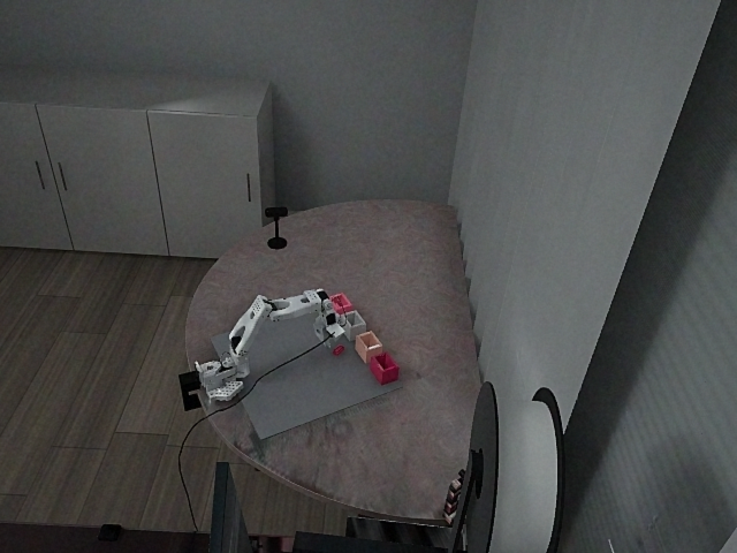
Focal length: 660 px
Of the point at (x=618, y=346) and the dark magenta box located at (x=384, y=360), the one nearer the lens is the point at (x=618, y=346).
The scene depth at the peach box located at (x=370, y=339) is 1.8 m.
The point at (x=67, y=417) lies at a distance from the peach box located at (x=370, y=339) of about 1.4 m.
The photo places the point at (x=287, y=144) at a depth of 3.4 m.
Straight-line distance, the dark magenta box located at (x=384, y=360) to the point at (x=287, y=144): 1.9 m.
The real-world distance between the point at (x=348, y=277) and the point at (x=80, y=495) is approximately 1.2 m.
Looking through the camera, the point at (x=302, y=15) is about 3.0 m away.
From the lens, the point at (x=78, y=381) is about 2.6 m away.
